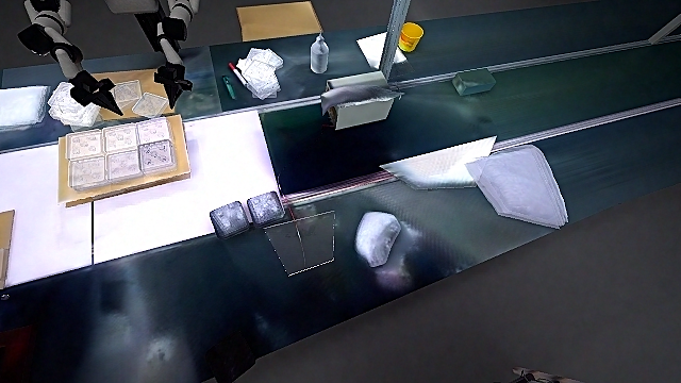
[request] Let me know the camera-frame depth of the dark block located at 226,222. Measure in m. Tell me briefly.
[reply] 0.956 m.
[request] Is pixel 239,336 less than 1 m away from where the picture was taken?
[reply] yes
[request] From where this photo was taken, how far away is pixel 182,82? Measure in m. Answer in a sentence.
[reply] It's roughly 0.965 m from the lens.
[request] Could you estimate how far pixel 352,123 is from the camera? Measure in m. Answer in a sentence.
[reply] It's 1.215 m away.
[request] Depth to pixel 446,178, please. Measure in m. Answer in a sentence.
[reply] I'd estimate 1.175 m.
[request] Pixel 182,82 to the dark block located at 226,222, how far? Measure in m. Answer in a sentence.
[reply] The distance is about 0.506 m.
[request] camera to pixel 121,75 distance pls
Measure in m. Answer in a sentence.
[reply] Its depth is about 1.202 m.
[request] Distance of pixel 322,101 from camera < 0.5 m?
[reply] no
